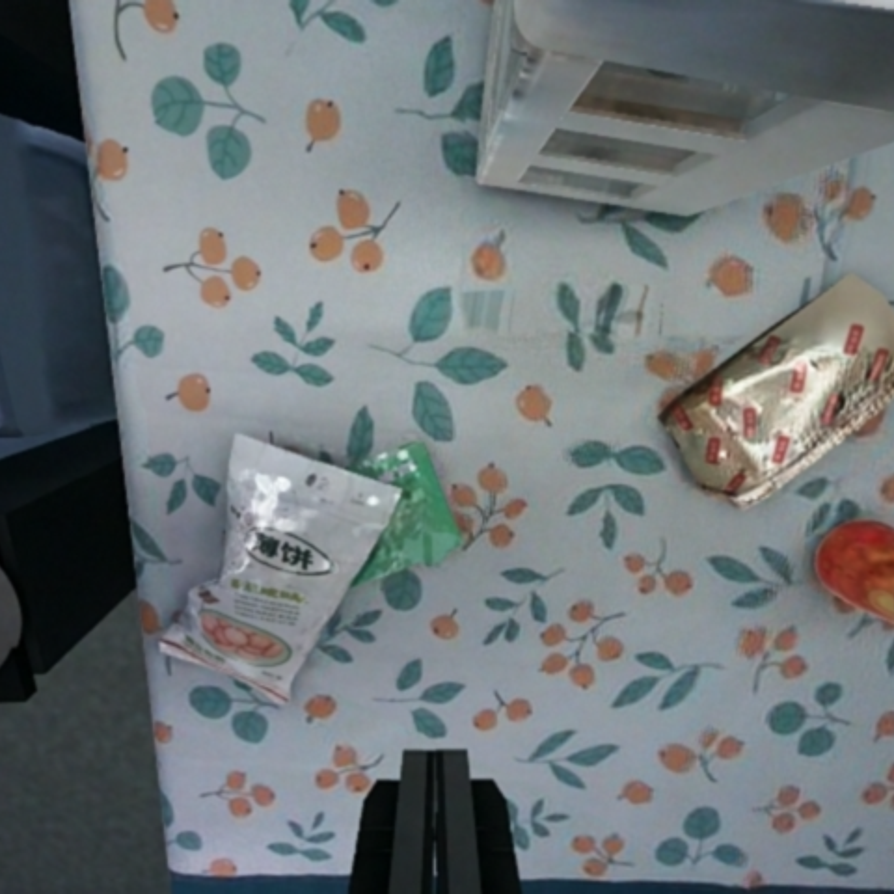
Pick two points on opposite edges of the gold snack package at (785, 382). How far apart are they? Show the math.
Actual span ≈ 9.2 cm
Edge pixels: (753, 339), (833, 446)
Apparent span = √((833 - 753)² + (446 - 339)²) = 134 px
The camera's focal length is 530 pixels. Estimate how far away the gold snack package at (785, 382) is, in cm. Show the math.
Distance from the camera = focal length · actual span / apparent span = 530 · 9.2 / 134 = 36.4 cm
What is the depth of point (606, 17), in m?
0.15
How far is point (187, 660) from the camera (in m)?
0.43
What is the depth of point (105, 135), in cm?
34.0
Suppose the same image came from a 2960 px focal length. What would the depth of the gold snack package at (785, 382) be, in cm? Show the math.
Distance from the camera = focal length · actual span / apparent span = 2960 · 9.2 / 134 = 203.2 cm
